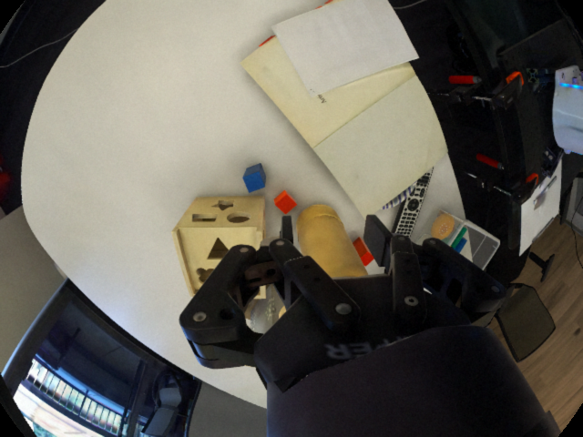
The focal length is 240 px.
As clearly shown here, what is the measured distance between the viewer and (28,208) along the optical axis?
1.322ft

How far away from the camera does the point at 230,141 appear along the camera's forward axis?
0.406 meters

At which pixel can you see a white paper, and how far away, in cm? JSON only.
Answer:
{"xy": [334, 57], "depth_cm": 31.2}

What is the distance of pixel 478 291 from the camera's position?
0.261ft

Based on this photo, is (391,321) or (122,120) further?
(122,120)

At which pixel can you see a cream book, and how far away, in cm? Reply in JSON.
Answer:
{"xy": [364, 144], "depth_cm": 38.2}

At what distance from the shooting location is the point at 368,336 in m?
0.068

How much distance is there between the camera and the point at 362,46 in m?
0.304

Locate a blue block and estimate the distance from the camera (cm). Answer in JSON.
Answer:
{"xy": [252, 183], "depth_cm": 38.5}

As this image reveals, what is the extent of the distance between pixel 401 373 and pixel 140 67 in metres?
0.517

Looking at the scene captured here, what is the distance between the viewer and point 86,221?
1.471ft

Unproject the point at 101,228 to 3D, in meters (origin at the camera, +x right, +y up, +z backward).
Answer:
(-0.475, -0.026, -0.462)

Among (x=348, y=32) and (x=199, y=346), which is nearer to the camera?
(x=199, y=346)

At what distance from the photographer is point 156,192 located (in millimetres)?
437

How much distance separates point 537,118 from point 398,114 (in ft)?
1.008

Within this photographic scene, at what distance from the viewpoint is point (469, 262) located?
9.6 centimetres

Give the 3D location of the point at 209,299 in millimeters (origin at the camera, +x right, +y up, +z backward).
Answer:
(-30, -30, -81)

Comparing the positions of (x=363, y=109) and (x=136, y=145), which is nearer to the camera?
(x=363, y=109)

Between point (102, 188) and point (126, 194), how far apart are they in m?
0.070

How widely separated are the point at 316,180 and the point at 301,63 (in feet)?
0.726
